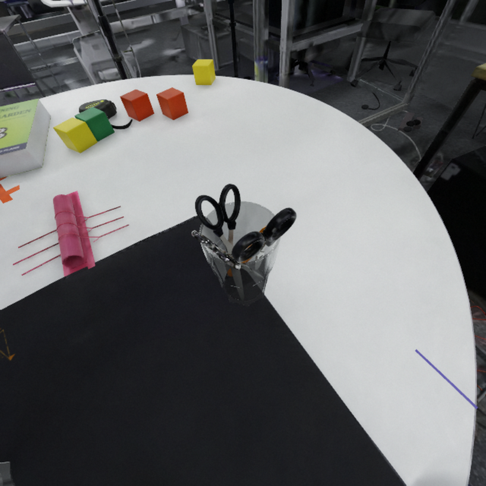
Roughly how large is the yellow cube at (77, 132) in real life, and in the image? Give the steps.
Real span ≈ 6.8 cm
Opposite edges: (63, 142), (88, 126)
Apparent span = √((88 - 63)² + (142 - 126)²) = 30 px
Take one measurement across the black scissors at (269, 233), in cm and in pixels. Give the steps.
Real span ≈ 6.1 cm
Opposite edges: (234, 258), (296, 216)
Apparent span = √((296 - 234)² + (258 - 216)²) = 75 px
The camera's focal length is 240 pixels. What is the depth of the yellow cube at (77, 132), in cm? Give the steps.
Distance from the camera = focal length × real span / apparent span = 240 × 6.8 / 30 = 54.4 cm
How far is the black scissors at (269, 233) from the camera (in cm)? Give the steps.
Distance from the camera = focal length × real span / apparent span = 240 × 6.1 / 75 = 19.5 cm
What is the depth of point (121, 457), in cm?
22.6
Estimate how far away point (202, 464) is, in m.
0.22
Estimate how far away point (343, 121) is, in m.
0.55
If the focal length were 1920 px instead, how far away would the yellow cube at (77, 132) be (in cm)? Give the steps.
Distance from the camera = focal length × real span / apparent span = 1920 × 6.8 / 30 = 435.2 cm
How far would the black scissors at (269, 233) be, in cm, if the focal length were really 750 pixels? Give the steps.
Distance from the camera = focal length × real span / apparent span = 750 × 6.1 / 75 = 61.0 cm
